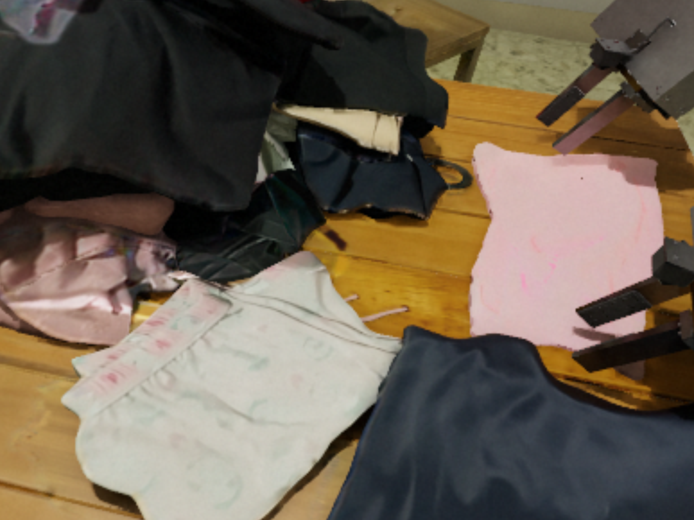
1. How far is the folded beige garment near <363, 128> from me, looking through this camera? No need to be exact. Reply in plain English.
I'd say 60 centimetres.
2. Distance of the folded beige garment near <363, 128> relative to the folded white patterned shorts near <212, 379>? No need to be exact. Reply in plain English.
31 centimetres
3. What depth would a depth sensor at the camera report for the folded navy garment near <562, 519>? No need to be exact. Reply in plain English.
It's about 37 centimetres away.
4. Tell me how far into the scene the black sweater near <97, 36> sits, measured from the camera. No need to be exact. Reply in plain English.
Depth: 40 centimetres.
5. Please estimate how far the folded navy garment near <562, 519> lies from point <490, 468>. No need to be exact. Reply in plain English.
Straight line: 5 centimetres.
